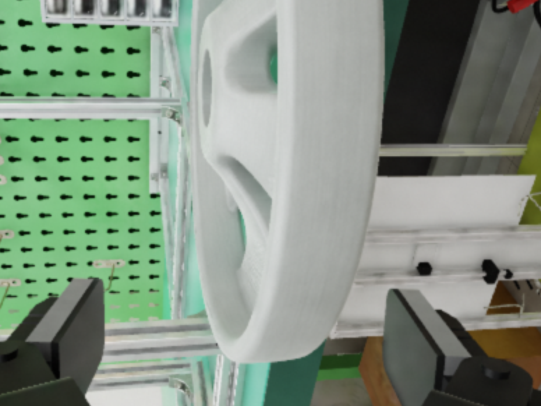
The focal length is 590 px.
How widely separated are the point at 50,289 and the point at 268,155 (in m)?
1.317

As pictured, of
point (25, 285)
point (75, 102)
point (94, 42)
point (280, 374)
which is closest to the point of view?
point (280, 374)

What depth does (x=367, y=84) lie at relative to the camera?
194mm

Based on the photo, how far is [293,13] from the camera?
0.186 metres

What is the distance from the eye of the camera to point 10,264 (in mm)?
1380

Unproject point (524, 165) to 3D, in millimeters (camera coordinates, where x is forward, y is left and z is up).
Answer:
(1370, -569, 87)

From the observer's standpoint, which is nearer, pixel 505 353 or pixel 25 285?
pixel 505 353

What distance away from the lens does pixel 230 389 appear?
473mm

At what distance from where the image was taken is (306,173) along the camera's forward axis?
0.645ft

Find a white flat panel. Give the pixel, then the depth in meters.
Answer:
[428,235], 1.064 meters

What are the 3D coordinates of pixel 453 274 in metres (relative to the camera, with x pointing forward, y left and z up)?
(1.130, -0.337, -0.130)

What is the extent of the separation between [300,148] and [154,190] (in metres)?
1.145

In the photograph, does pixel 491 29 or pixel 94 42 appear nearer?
pixel 94 42

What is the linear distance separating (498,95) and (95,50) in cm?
92.3

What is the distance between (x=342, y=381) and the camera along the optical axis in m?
1.870

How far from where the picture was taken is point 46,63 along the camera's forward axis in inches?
43.92

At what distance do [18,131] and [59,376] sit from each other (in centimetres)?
119.0

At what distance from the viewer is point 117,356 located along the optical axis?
1.369 ft
